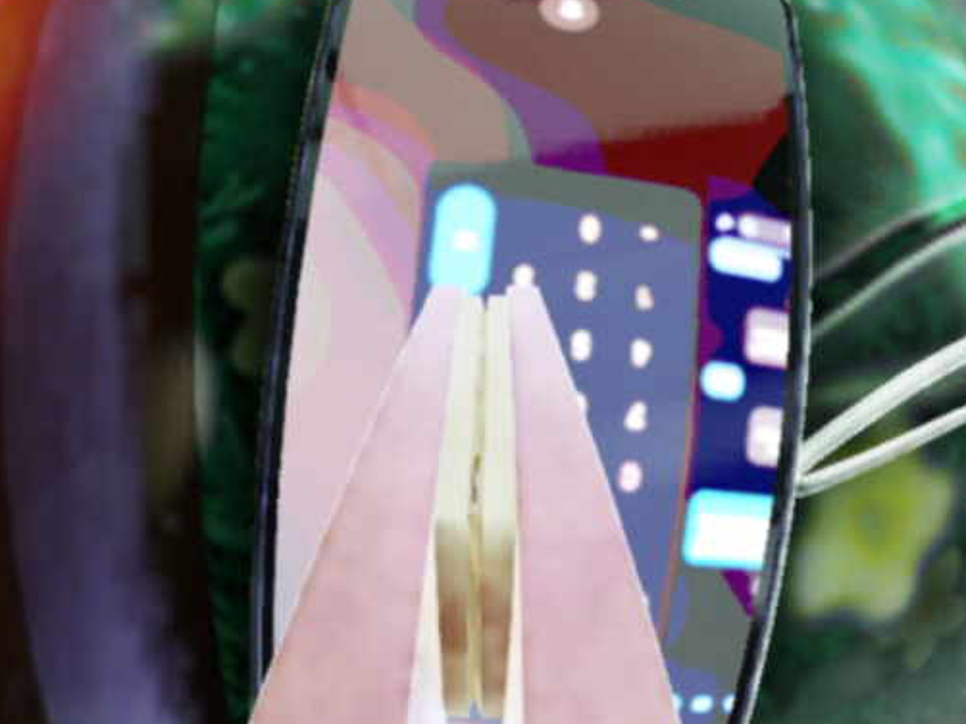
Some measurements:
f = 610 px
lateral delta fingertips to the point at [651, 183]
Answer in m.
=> right by 0.023 m
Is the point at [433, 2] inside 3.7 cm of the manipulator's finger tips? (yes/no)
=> no
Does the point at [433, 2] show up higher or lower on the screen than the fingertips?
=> higher
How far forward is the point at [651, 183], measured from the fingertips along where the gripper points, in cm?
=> approximately 2.0 cm
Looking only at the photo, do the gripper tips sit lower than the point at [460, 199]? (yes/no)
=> yes
